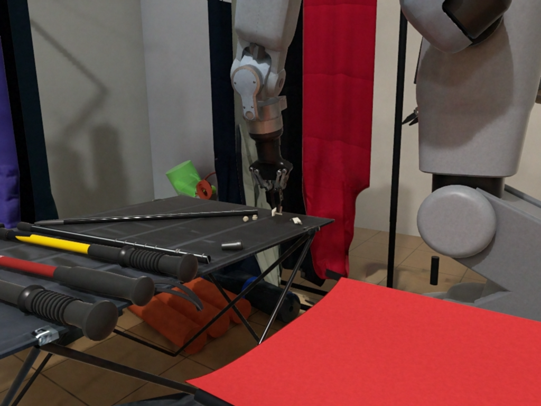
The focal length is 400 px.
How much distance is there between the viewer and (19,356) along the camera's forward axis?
1286 millimetres

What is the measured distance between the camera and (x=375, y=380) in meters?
0.489

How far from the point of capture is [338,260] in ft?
4.012

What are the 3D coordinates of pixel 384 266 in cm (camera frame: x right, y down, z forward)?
(58.6, 32.5, 206.6)

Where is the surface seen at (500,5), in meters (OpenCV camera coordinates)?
(0.337, -0.291, 0.590)

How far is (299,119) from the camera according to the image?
4.649 ft

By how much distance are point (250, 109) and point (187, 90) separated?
50.66 inches

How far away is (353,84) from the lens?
1.221m

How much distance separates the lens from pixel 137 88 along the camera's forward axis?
2.041 m

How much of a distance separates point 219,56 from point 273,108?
2.752 feet

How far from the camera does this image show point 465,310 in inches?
24.79

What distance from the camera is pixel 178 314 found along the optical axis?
1.376m

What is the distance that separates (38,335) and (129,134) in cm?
173.2

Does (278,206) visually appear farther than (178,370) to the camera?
No

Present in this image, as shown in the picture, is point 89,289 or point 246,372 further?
point 89,289

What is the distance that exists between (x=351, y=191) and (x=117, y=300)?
0.902 metres

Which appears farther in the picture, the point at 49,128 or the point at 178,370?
the point at 49,128
